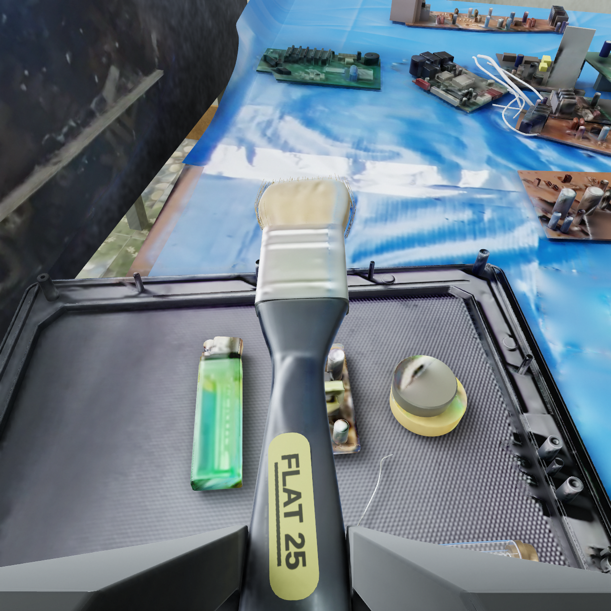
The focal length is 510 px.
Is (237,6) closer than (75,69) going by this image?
No

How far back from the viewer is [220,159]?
1.465 ft

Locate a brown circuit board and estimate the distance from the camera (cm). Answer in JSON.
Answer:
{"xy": [553, 192], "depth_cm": 41.2}

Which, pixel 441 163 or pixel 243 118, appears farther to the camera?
pixel 243 118

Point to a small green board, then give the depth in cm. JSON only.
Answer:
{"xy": [327, 62], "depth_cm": 57.1}

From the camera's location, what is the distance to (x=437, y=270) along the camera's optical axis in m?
0.342

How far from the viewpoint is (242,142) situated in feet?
1.530

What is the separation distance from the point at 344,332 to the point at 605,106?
41.2 centimetres

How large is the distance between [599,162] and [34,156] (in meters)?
0.536

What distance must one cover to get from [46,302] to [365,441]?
0.213 metres

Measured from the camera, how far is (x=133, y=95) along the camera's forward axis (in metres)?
0.638

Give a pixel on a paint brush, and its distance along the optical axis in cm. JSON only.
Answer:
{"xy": [291, 275], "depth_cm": 14.9}

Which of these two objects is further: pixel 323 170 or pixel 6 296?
pixel 6 296

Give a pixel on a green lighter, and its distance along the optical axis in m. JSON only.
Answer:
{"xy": [213, 389], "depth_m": 0.262}

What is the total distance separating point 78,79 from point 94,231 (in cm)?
17.4

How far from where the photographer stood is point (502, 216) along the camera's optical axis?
39.6 cm

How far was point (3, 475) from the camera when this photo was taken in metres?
0.244

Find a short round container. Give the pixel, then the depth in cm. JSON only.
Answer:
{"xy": [424, 395], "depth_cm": 25.0}

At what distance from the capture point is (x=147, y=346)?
0.978 ft

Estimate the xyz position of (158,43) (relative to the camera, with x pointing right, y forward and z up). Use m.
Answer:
(-0.203, 0.699, 0.361)

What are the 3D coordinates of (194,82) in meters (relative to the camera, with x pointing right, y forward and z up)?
(-0.182, 0.833, 0.366)

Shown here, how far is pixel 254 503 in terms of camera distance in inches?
4.12
